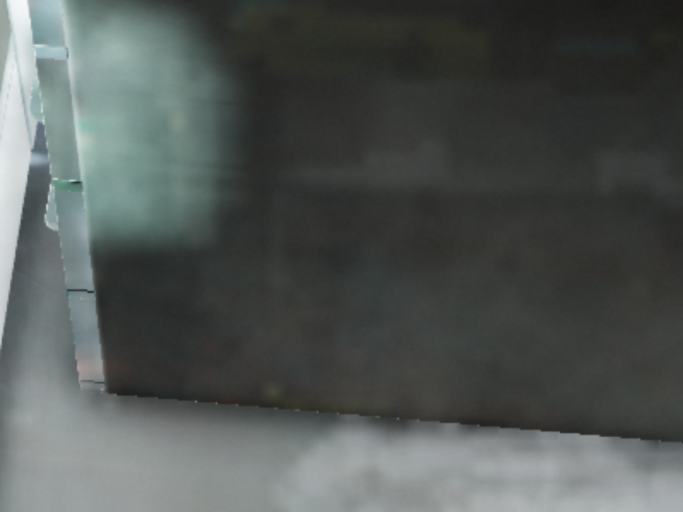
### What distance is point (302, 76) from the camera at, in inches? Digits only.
11.2

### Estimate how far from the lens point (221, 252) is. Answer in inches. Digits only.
13.1

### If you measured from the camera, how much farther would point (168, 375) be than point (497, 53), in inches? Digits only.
3.8

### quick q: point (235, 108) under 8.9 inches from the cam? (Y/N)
N

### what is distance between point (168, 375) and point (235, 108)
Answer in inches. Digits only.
3.7

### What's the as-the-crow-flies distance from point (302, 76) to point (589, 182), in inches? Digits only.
2.0

